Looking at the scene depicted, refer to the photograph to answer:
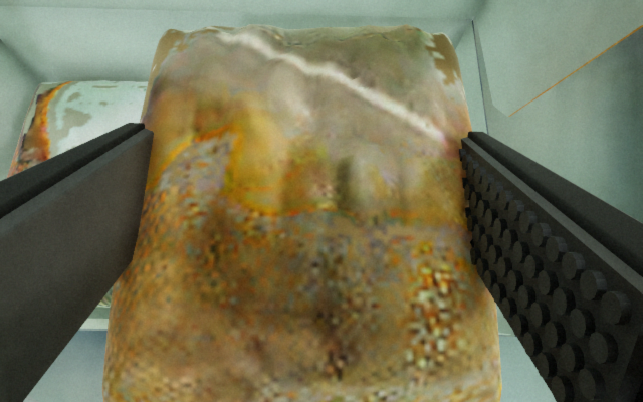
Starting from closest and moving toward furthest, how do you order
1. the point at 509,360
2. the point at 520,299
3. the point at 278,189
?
the point at 520,299, the point at 278,189, the point at 509,360

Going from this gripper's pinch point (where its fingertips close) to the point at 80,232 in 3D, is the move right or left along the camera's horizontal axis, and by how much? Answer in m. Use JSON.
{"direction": "left", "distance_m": 0.031}

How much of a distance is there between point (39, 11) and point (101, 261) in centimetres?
12.7

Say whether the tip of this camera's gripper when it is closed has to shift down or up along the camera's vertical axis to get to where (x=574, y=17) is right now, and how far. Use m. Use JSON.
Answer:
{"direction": "up", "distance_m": 0.029}

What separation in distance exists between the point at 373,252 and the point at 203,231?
3.0cm

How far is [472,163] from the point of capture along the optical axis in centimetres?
8.5

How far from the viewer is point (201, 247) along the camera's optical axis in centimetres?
8.0

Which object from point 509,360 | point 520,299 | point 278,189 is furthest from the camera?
point 509,360

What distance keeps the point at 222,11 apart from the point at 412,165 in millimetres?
103

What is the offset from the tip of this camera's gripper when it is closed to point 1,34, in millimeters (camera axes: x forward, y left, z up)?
(54, 112, 51)

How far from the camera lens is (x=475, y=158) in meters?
0.086

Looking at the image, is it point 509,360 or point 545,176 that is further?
point 509,360

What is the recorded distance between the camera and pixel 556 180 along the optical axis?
0.069 metres

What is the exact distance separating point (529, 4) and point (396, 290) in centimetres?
8.3

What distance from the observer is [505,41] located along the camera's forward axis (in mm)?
126

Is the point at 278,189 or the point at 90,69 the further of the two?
the point at 90,69

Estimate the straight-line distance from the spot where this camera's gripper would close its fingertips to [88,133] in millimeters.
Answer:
89

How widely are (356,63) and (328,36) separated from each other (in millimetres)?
11

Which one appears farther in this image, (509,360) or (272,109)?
(509,360)

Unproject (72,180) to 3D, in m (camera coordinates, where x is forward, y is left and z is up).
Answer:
(0.066, 0.036, 0.003)

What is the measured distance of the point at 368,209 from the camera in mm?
82

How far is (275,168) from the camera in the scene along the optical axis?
85 mm

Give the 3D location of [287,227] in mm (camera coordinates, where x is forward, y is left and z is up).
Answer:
(80, 6, -5)

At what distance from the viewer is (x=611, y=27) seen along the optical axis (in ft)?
0.264

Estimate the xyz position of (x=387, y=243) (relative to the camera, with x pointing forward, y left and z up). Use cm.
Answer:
(8.1, -1.2, -0.8)

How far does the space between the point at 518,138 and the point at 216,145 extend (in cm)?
15.1

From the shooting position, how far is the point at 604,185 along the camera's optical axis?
187mm
